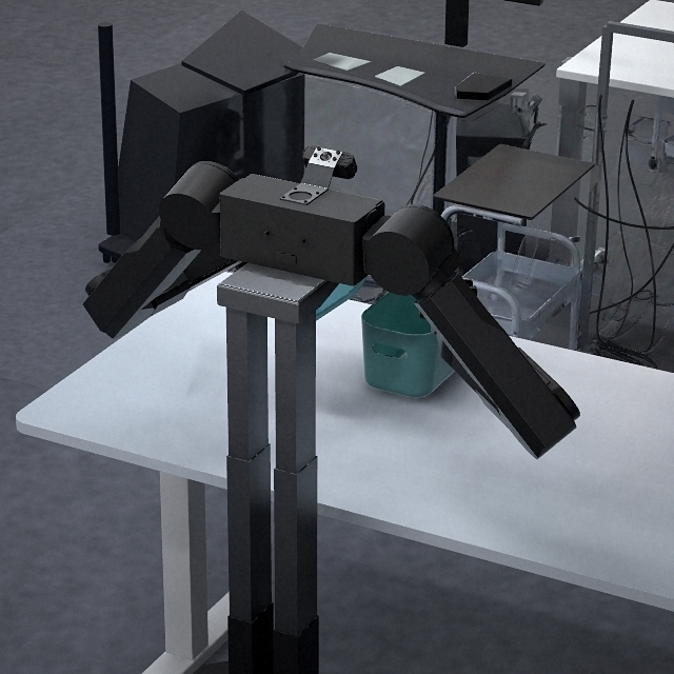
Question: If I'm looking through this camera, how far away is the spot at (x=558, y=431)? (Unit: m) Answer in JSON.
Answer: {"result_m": 3.69}

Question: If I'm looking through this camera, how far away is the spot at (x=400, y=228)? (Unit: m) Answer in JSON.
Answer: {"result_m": 3.62}

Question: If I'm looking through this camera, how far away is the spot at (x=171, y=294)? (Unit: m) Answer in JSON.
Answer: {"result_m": 4.12}

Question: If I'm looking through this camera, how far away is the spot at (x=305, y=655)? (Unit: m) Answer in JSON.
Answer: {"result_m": 3.97}

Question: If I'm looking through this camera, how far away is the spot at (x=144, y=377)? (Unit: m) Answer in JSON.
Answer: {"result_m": 4.45}

